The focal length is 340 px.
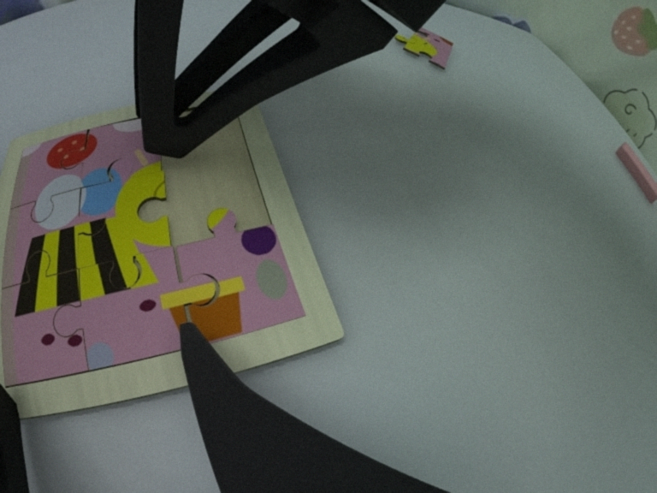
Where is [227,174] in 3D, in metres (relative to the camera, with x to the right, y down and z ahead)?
(-0.033, -0.024, 0.107)

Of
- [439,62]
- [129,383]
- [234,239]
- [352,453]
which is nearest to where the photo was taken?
[352,453]

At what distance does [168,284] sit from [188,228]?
0.064 ft

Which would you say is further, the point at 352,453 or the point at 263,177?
the point at 263,177

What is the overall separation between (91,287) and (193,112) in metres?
0.06

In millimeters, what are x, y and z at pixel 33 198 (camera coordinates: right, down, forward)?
(-99, -16, 82)

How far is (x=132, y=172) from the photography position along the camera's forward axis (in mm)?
96

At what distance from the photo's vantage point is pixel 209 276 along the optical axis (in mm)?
88

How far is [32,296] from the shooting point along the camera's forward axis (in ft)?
0.23

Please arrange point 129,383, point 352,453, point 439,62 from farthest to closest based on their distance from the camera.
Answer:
point 439,62
point 129,383
point 352,453

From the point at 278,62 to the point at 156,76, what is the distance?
0.107 feet

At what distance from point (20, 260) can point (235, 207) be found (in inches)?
2.87

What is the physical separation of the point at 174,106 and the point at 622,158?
351 millimetres

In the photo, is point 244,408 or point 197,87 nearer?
point 244,408

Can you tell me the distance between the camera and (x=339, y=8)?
0.06 meters

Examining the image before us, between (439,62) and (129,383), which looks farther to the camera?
(439,62)

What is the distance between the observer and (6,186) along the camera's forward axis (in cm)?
8.1

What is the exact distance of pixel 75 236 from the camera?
81mm

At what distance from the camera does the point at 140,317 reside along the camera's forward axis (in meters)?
0.08

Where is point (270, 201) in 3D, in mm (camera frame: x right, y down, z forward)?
(-18, -14, 103)

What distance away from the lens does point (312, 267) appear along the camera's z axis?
9.6 centimetres

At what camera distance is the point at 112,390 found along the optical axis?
0.217 ft
